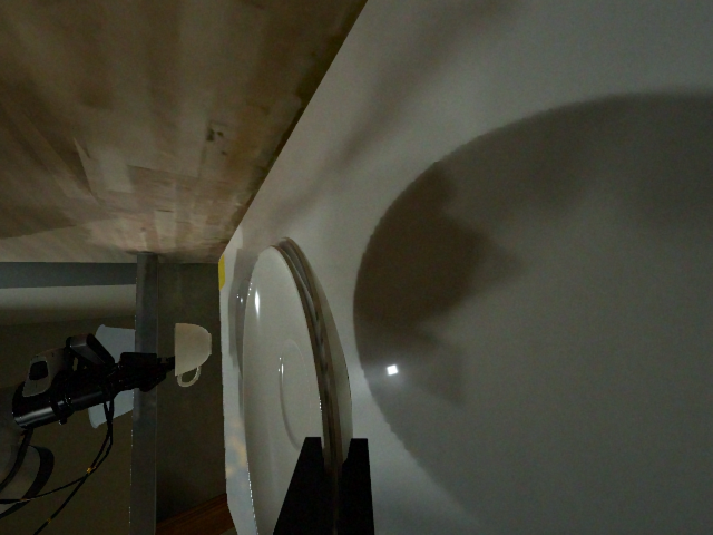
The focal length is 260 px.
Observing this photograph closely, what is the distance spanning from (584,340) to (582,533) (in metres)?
0.061

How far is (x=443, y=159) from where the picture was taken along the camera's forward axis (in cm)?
12.4

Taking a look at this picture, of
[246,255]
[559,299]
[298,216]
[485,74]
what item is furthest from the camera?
[246,255]

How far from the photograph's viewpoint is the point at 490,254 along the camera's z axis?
0.347 ft

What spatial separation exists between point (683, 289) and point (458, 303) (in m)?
0.065

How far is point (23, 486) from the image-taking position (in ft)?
1.443

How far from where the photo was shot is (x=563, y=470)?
0.086 meters

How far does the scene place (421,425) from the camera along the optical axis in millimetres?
135

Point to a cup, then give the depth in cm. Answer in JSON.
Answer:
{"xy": [195, 343], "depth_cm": 52.4}

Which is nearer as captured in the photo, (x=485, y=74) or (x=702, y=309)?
(x=702, y=309)

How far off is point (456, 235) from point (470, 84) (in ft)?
0.216

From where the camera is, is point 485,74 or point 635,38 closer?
point 635,38

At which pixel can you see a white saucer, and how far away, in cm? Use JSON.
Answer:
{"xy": [340, 401], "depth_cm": 6.7}

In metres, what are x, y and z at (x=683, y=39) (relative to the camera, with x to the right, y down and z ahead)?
(0.083, -0.058, 0.066)

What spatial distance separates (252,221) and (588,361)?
1.421ft

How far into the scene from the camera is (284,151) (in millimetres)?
301

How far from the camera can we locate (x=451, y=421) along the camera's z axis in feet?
0.395

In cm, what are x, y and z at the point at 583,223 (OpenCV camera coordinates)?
(7.2, -1.4, 8.2)

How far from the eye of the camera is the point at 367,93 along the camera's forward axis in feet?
0.568
